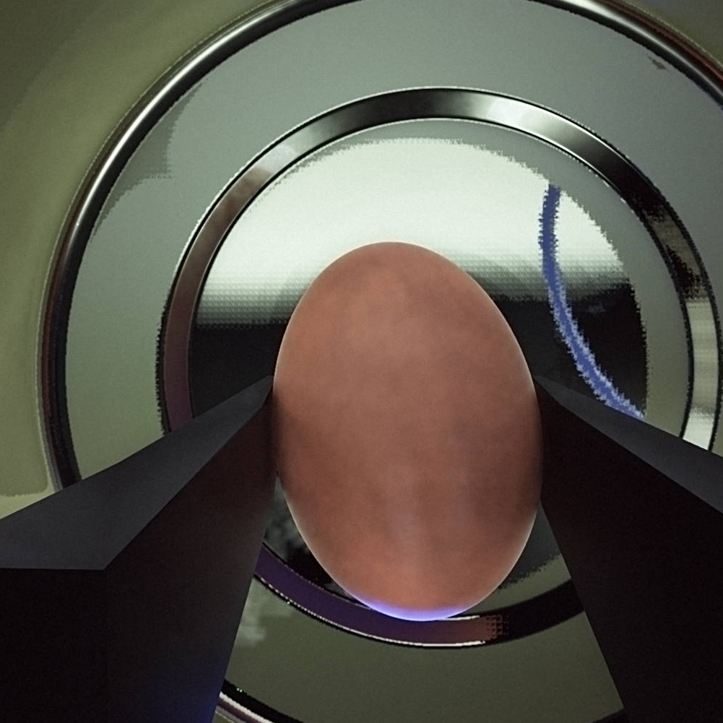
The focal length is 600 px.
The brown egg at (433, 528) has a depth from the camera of 0.078 meters.
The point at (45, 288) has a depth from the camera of 0.145 meters.
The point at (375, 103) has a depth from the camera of 0.150 meters.
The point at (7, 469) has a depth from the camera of 0.131 meters.
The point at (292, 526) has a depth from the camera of 0.150 meters.
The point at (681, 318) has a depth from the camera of 0.150 meters.
